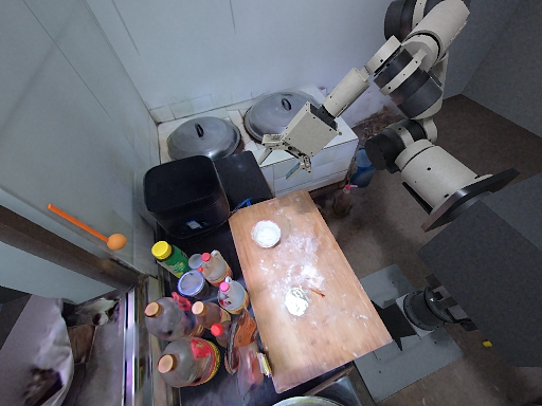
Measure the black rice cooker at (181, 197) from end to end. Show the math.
Actual size ≈ 28.4 cm
Edges: (146, 209), (222, 184)
Size in pixels = √((222 − 146)² + (209 − 184)²) = 80 px
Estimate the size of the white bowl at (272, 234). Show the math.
Actual size ≈ 11.4 cm
Edges: (256, 243), (276, 223)
Size in pixels = √((276 − 256)² + (243 − 223)²) = 28 px
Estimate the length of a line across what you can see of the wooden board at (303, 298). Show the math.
Actual size ≈ 65.7 cm
Edges: (260, 203), (335, 368)
Size in pixels = √((335 − 260)² + (368 − 203)²) = 181 px
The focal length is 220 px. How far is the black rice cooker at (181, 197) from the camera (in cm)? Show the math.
Distance from the camera = focal length × actual size / size in pixels = 220 × 28.4 / 80 = 78.1 cm
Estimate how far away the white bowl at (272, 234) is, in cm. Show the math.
Distance from the camera = focal length × actual size / size in pixels = 220 × 11.4 / 28 = 89.6 cm
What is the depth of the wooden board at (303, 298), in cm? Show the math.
Distance from the camera = focal length × actual size / size in pixels = 220 × 65.7 / 181 = 79.9 cm
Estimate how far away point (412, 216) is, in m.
1.850
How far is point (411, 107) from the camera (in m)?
0.352
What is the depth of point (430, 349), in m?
1.093
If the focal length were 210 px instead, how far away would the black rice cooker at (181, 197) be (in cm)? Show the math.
Distance from the camera = focal length × actual size / size in pixels = 210 × 28.4 / 80 = 74.5 cm
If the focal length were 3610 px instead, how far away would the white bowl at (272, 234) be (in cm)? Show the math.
Distance from the camera = focal length × actual size / size in pixels = 3610 × 11.4 / 28 = 1469.8 cm
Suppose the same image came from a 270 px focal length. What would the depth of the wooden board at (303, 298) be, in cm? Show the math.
Distance from the camera = focal length × actual size / size in pixels = 270 × 65.7 / 181 = 98.0 cm
